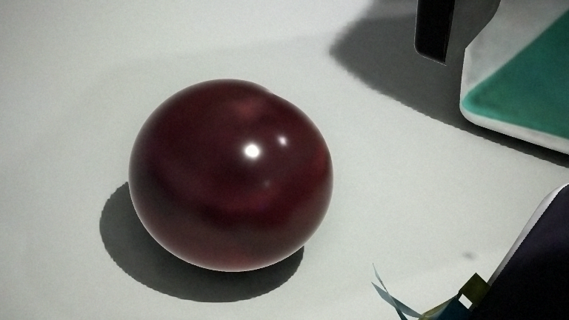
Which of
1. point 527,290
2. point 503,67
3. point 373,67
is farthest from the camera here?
point 373,67

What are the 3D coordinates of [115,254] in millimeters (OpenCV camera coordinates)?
(-45, 25, 500)

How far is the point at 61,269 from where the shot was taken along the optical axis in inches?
19.41

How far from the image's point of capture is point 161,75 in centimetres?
56.4

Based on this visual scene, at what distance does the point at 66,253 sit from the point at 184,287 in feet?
0.108

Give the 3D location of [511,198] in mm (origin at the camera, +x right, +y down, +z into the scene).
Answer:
(66, 11, 541)

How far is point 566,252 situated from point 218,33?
0.697 ft

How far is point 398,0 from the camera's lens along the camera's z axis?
0.613 meters

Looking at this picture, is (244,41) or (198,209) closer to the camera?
(198,209)

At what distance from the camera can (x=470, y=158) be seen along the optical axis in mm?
552

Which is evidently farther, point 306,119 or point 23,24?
point 23,24

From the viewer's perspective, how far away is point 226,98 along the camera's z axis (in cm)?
48.3

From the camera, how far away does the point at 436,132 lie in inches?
22.06

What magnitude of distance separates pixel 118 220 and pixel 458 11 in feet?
0.681

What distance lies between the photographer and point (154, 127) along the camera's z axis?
0.485 meters

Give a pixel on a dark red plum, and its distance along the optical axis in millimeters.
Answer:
(258,165), 473 millimeters

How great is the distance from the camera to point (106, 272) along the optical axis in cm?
49.4

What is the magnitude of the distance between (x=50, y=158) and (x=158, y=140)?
5.8 cm
